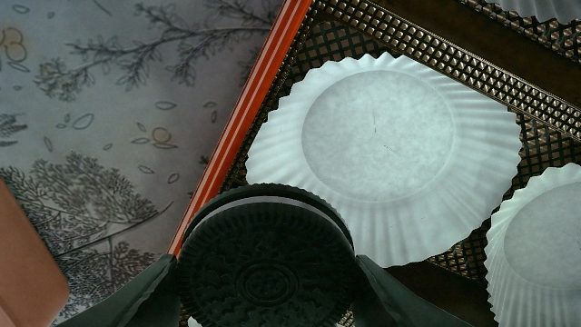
What's the distance between the black round cookie at (266, 282) and the point at (339, 165)? -> 0.094 metres
What depth would a depth sensor at the camera report for the point at (326, 107)? -> 0.211 metres
Compute the depth of the point at (172, 277) in camera coordinates. -> 0.134 metres
